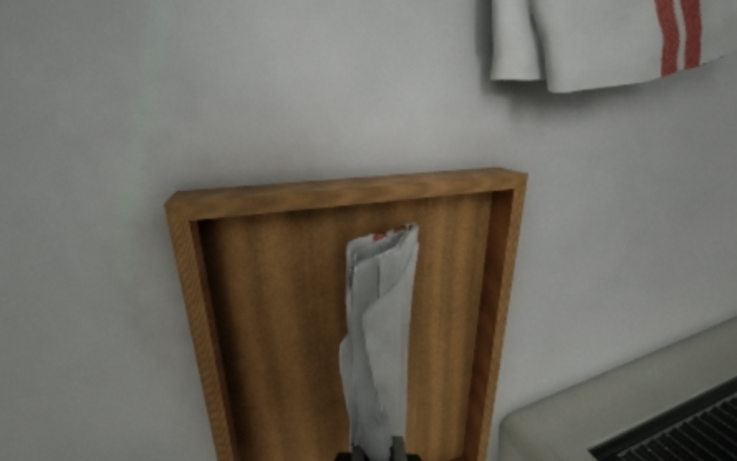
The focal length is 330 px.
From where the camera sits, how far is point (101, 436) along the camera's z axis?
17.7 centimetres

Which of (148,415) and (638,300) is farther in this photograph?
(638,300)

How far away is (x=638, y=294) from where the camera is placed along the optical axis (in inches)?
11.72

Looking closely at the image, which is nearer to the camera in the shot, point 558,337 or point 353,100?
point 353,100

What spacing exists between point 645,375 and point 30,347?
0.44 metres

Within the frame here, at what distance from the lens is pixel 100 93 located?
0.426 feet

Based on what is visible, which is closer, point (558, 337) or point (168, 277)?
point (168, 277)

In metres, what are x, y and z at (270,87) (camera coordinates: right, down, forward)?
(-0.046, -0.067, 0.150)

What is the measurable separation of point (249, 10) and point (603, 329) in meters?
0.35

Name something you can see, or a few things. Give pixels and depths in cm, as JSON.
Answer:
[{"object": "wooden tray", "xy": [201, 335], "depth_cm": 15.1}]

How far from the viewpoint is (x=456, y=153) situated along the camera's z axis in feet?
0.64

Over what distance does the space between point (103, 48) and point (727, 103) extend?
397 mm

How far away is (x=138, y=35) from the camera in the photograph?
5.04 inches

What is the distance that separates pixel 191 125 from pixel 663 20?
9.43 inches

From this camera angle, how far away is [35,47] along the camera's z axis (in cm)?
11.9

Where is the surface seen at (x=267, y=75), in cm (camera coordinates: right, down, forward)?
(-4.7, -7.2, 14.8)

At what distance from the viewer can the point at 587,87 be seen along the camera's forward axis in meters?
0.17

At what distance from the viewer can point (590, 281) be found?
0.889 ft
